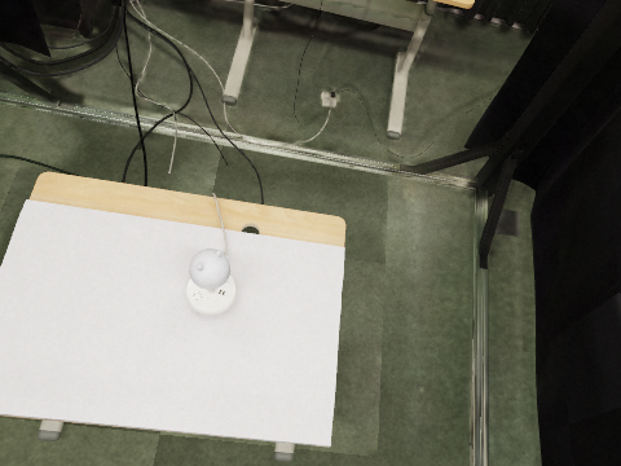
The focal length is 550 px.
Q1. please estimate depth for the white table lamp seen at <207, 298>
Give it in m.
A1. 1.32

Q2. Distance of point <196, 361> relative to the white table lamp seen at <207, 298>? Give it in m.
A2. 0.15

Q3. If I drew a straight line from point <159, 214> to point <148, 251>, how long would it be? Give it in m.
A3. 0.12

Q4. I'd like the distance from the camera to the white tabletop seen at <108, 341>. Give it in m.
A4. 1.28

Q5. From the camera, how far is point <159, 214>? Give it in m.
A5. 1.46

